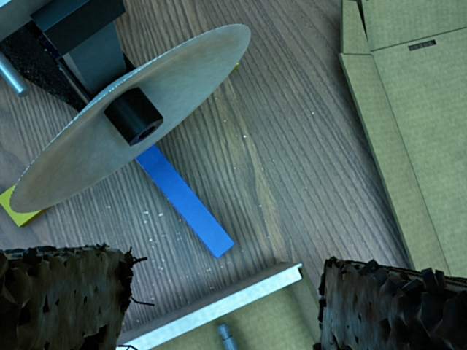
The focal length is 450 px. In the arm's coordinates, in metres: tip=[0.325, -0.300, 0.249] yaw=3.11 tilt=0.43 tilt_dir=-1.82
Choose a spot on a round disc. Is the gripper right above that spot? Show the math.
Round disc: pixel (114, 121)
Going straight down, the gripper lands at: (196, 261)
Gap right in the picture ≈ -0.042 m
Gap up in the picture ≈ 0.069 m
Picture right, in the arm's axes = (cos(yaw), sin(yaw)) = (cos(3.11), sin(3.11)) = (-1.000, 0.032)
Picture up, in the arm's axes = (-sin(yaw), cos(yaw)) = (-0.032, -1.000)
Move = gap right × picture right + gap up × picture up = -0.042 × (-1.000, 0.032) + 0.069 × (-0.032, -1.000) = (0.040, -0.070) m
Target = tip + move = (0.325, -0.300) + (0.040, -0.070) = (0.365, -0.370) m
Distance to move = √(0.040² + (-0.070)²) = 0.081 m
Lined up (within 0.02 m)? 0.081 ≥ 0.02, so no
